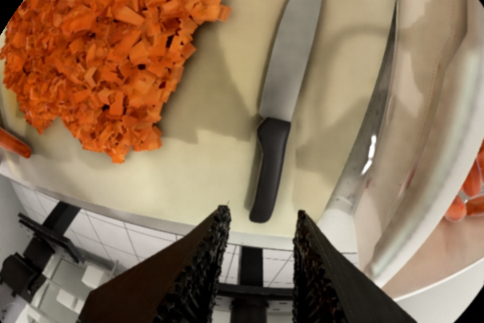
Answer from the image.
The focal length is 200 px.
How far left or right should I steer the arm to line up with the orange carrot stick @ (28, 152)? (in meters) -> 0.268 m to the left
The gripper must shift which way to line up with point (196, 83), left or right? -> Left
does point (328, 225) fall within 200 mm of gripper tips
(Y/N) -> Y
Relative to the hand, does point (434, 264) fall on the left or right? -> Right
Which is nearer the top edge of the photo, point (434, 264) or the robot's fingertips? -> The robot's fingertips
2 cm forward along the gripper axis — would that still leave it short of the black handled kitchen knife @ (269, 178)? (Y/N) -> Y
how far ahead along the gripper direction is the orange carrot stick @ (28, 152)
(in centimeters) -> 1.9 cm
